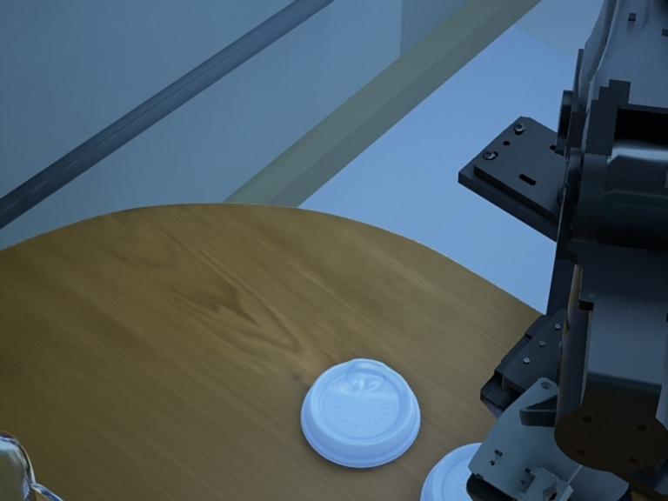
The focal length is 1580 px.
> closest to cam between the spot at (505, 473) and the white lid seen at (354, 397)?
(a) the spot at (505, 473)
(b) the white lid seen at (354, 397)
a
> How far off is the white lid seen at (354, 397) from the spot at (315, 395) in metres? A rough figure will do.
0.03 m
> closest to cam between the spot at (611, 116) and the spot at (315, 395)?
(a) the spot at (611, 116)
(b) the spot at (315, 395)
a
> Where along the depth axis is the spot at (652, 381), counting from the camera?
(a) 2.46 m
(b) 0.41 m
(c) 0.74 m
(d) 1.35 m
c
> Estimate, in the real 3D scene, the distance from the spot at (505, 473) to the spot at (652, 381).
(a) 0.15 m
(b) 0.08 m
a
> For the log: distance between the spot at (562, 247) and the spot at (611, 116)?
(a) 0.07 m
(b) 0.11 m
a
